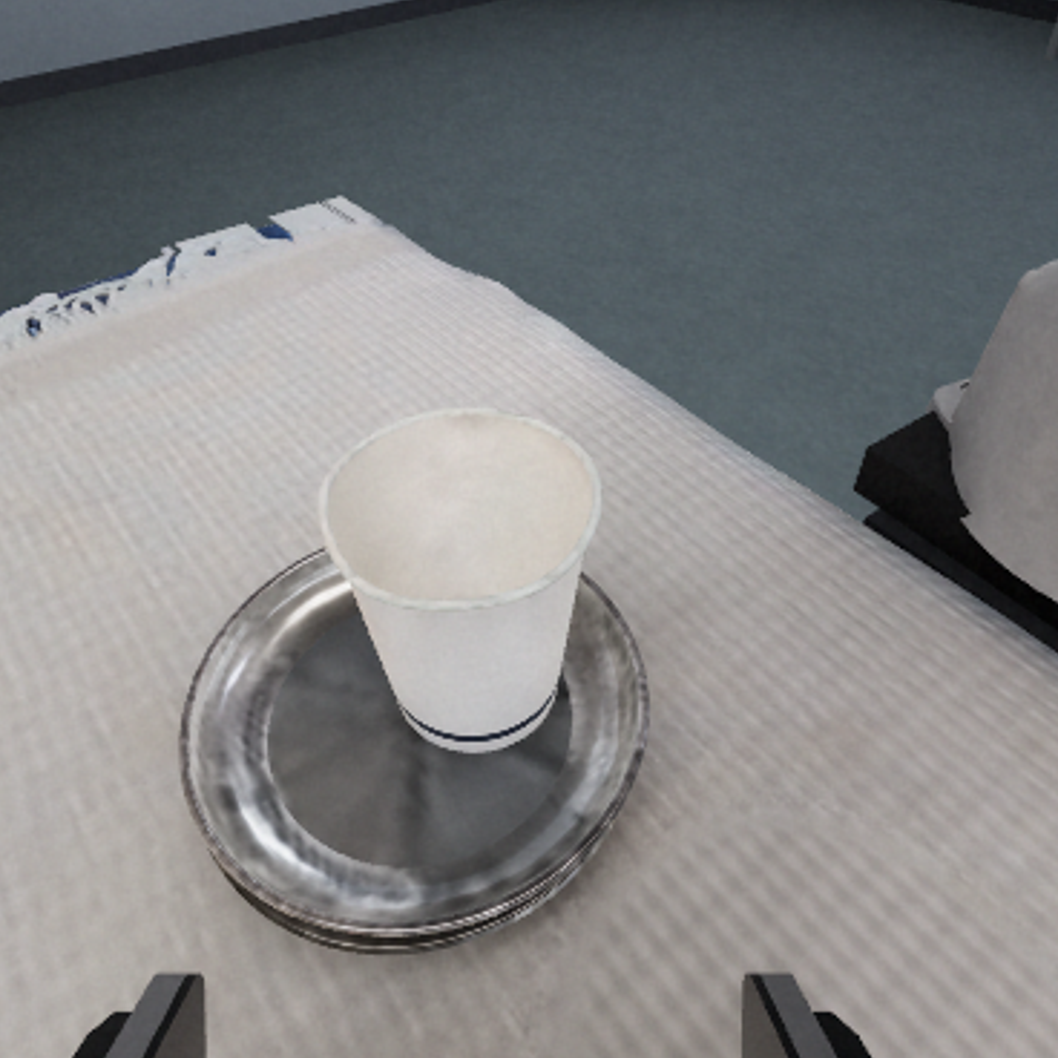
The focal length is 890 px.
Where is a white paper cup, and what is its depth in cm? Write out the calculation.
Pixel: (429, 527)
Edge pixels: (416, 414), (552, 701)
Apparent span = √((552 - 416)² + (701 - 414)²) = 318 px
Real span ≈ 9.4 cm
Distance = focal length · real span / apparent span = 890 · 9.4 / 318 = 26.3 cm
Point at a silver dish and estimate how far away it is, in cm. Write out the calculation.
Pixel: (306, 679)
Edge pixels: (181, 724), (638, 770)
Apparent span = √((638 - 181)² + (770 - 724)²) = 459 px
Real span ≈ 13.6 cm
Distance = focal length · real span / apparent span = 890 · 13.6 / 459 = 26.4 cm
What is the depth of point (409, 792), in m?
0.259
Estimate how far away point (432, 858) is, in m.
0.245
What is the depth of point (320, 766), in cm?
26.7
